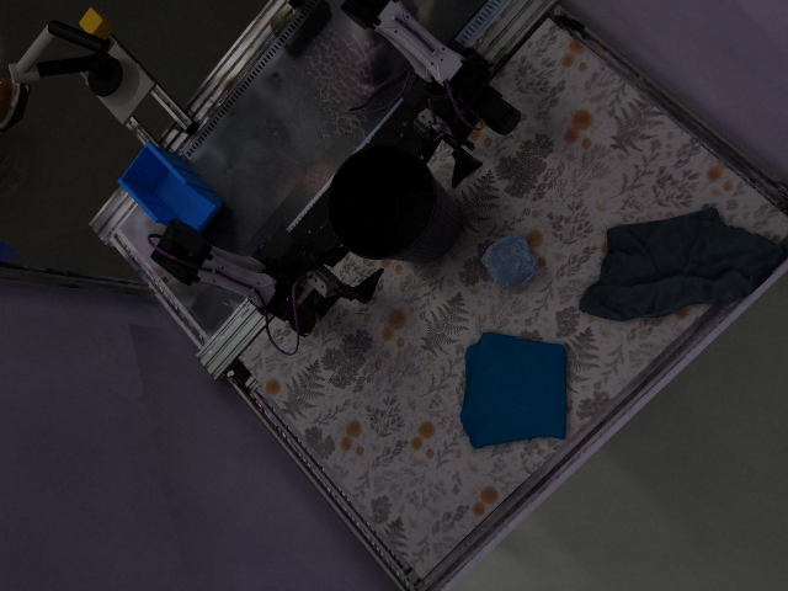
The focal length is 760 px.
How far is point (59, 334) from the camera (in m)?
1.59
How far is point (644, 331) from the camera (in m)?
1.59
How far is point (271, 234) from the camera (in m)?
1.91
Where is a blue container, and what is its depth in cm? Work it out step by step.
Position in the image: (155, 165)
Opposite edges: (136, 157), (205, 226)
Size in pixels = sqrt((205 - 136)^2 + (226 - 157)^2) = 98 px
Actual size ≈ 24.8 cm
Distance = focal length * actual size / size in pixels = 760 * 24.8 / 98 = 192.3 cm
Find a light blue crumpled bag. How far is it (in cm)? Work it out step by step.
Position in the image: (502, 257)
Opposite edges: (500, 239), (519, 286)
Size in pixels = sqrt((519 - 500)^2 + (286 - 239)^2) = 51 px
Actual size ≈ 11.2 cm
Distance = focal length * actual size / size in pixels = 760 * 11.2 / 51 = 166.9 cm
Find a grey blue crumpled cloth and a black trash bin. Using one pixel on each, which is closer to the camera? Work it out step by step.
Grey blue crumpled cloth: pixel (632, 287), depth ≈ 158.6 cm
Black trash bin: pixel (399, 196), depth ≈ 180.1 cm
Comparison: 158.6 < 180.1
Answer: grey blue crumpled cloth
